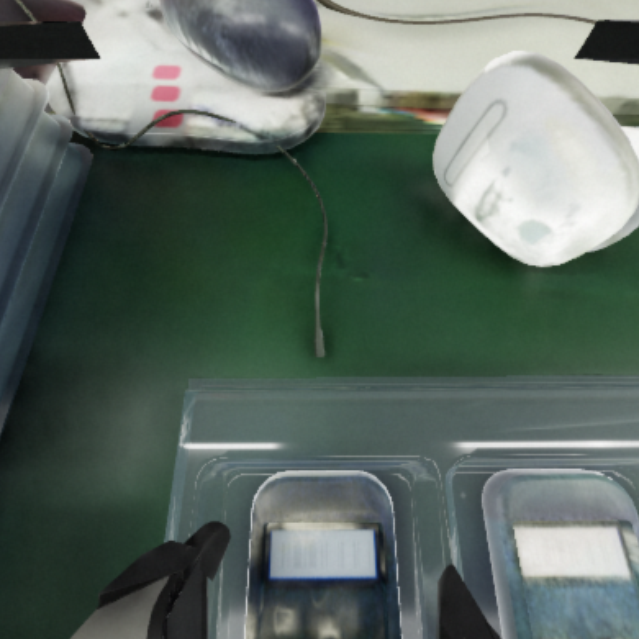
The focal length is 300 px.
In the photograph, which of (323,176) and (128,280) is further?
(323,176)

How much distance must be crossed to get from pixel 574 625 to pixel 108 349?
8.42 inches

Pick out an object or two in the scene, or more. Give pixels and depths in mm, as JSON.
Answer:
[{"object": "white handheld scanner", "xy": [528, 113], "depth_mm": 118}, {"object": "cable plug", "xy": [317, 335], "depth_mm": 137}, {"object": "dark computer mouse", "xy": [262, 53], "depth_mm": 163}]

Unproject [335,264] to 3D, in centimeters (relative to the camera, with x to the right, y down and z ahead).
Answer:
(0.8, -2.8, 16.0)

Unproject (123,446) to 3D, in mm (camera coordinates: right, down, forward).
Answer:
(-86, 56, 129)

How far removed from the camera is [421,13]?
211 millimetres

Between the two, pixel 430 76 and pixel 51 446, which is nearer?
pixel 51 446

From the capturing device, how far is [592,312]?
149mm

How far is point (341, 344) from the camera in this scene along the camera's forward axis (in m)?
0.144

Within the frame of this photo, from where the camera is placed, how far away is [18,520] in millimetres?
119

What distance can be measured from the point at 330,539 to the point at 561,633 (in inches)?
3.23

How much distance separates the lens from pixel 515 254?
154mm

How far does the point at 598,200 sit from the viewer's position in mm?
117

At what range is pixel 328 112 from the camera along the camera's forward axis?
0.194m

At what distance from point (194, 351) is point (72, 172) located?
132mm

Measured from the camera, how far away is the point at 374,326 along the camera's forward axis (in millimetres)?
148

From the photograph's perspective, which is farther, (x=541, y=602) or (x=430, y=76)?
(x=430, y=76)

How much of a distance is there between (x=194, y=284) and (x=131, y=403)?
64 millimetres
